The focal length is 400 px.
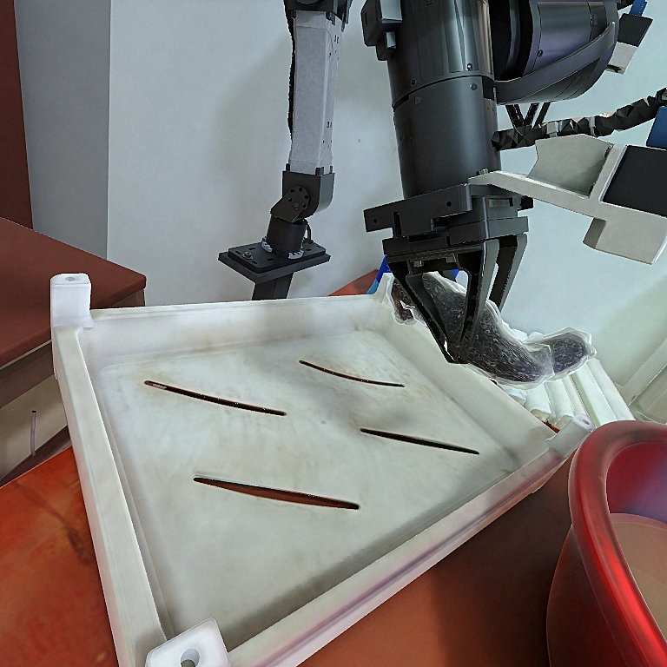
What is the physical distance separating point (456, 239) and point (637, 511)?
0.331 m

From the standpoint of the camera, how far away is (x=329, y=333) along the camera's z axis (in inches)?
19.96

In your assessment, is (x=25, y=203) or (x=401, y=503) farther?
(x=25, y=203)

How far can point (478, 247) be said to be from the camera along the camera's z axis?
0.205 m

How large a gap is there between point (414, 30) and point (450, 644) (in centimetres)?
36.4

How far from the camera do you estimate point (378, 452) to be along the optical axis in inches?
14.44

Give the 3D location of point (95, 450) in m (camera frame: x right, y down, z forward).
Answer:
(-0.140, 0.069, 0.236)

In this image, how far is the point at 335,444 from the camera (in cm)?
35.9

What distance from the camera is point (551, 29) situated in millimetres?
214

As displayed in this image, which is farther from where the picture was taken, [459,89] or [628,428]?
[628,428]

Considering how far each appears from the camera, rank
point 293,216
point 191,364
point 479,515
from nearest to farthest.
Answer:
point 479,515
point 191,364
point 293,216

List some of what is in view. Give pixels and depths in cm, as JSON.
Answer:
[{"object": "white plastic tray", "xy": [216, 584], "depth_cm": 23.6}]

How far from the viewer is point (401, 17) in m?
0.209

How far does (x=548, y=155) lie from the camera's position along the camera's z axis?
7.93 inches

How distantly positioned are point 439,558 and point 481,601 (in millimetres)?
49

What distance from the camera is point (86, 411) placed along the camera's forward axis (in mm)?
256

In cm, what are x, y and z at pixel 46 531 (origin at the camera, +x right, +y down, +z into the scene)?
(-17.4, 12.0, 24.3)

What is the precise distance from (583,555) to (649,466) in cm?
19.6
